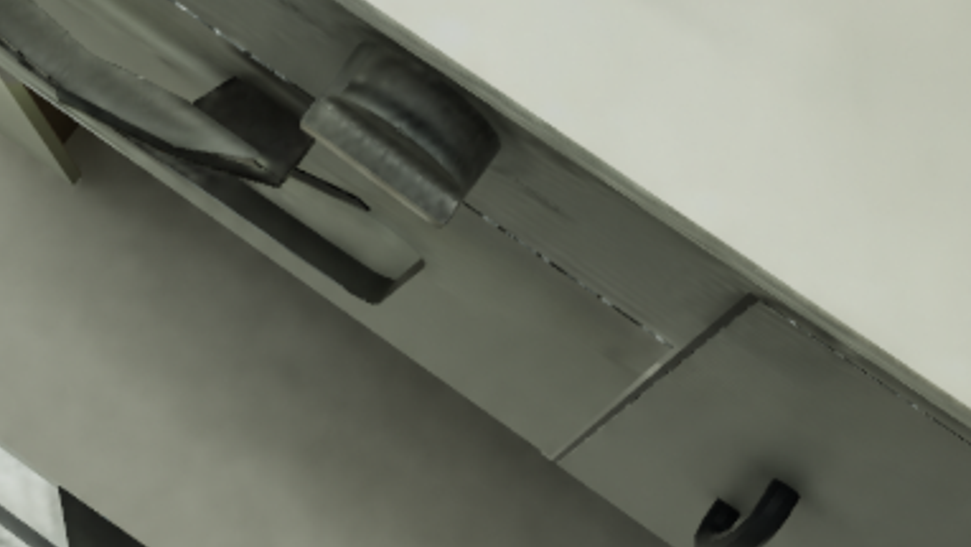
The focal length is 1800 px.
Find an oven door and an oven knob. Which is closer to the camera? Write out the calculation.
Oven door: pixel (97, 44), depth ≈ 57.9 cm
Oven knob: pixel (441, 141), depth ≈ 36.9 cm
Comparison: 36.9 < 57.9
Closer: oven knob
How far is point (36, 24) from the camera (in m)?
0.491
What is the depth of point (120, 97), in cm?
48.7
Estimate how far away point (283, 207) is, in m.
0.704
